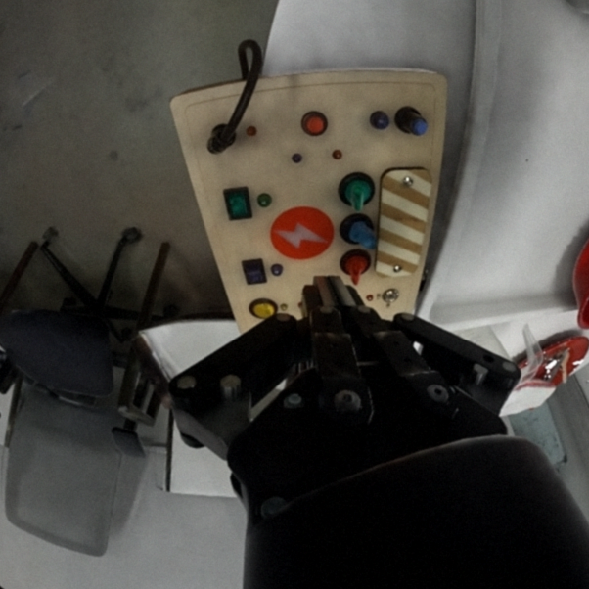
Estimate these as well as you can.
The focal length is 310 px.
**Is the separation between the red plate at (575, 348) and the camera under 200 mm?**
No

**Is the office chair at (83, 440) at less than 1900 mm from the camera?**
Yes

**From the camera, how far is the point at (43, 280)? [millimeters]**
1159 mm

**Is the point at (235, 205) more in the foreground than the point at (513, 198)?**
Yes

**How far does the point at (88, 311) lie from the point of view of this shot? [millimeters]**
1101 mm

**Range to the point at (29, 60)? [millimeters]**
511 mm

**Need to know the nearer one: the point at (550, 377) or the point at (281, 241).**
The point at (281, 241)

